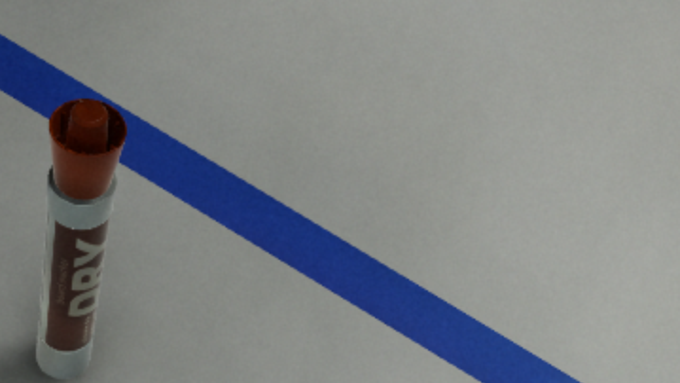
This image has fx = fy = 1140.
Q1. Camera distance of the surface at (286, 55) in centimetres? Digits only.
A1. 48.4

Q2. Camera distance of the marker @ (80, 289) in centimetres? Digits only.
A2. 32.5

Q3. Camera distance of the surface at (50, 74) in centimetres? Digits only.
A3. 44.4

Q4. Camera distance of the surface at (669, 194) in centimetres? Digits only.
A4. 49.2

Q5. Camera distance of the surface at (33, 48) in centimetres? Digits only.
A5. 45.0

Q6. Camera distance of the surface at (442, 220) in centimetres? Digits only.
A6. 45.0

